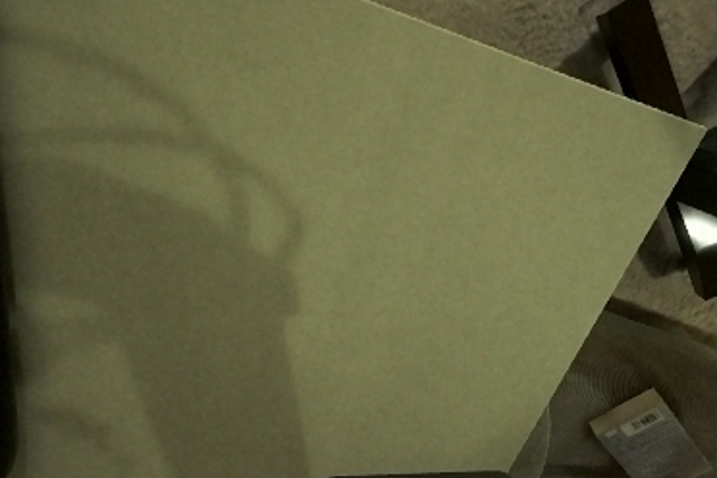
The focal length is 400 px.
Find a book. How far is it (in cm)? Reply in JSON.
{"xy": [654, 463], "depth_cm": 60.9}
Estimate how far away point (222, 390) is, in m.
0.180
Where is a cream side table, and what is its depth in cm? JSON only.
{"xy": [290, 288], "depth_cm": 15.9}
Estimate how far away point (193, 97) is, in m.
0.131
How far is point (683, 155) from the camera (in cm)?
13.7
